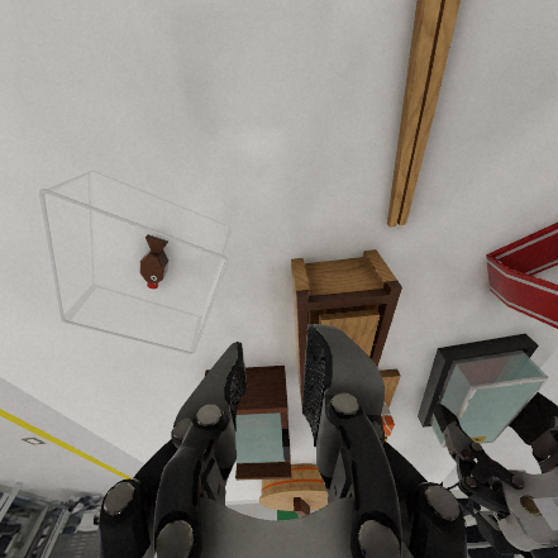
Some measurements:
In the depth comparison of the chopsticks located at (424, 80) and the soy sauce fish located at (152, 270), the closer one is the chopsticks.
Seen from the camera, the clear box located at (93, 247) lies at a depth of 17.5 cm.
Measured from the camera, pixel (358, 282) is 16.8 cm away.
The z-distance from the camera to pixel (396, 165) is 16.2 cm.
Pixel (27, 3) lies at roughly 12.2 cm from the camera.
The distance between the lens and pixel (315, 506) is 46.0 cm.
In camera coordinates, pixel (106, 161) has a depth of 15.3 cm.
